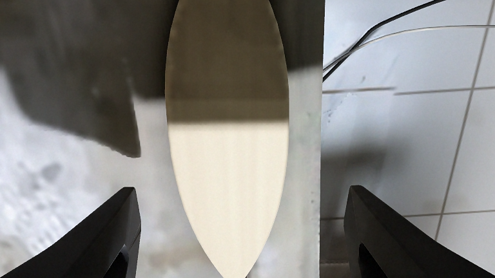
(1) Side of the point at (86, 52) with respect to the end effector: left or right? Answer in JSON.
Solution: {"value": "left"}
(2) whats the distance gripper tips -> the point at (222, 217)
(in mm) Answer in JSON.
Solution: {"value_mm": 21}
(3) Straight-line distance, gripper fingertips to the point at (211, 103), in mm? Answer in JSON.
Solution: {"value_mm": 27}
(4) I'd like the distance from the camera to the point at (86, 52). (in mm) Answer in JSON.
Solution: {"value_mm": 110}
